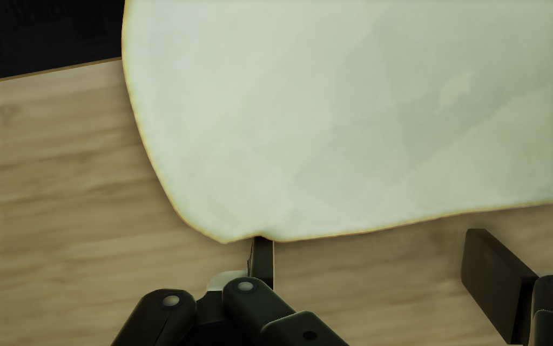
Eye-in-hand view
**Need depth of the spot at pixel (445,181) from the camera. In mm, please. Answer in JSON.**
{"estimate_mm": 142}

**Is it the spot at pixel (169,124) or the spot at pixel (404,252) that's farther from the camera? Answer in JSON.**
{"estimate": "spot at pixel (404,252)"}

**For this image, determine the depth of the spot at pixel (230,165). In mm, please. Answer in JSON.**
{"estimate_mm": 140}

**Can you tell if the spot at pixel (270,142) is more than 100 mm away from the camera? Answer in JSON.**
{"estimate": true}

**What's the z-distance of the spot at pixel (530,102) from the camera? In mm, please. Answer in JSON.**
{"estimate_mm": 135}

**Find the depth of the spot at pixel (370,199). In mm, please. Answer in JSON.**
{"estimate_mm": 143}

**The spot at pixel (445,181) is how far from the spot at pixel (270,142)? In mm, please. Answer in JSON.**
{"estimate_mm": 57}

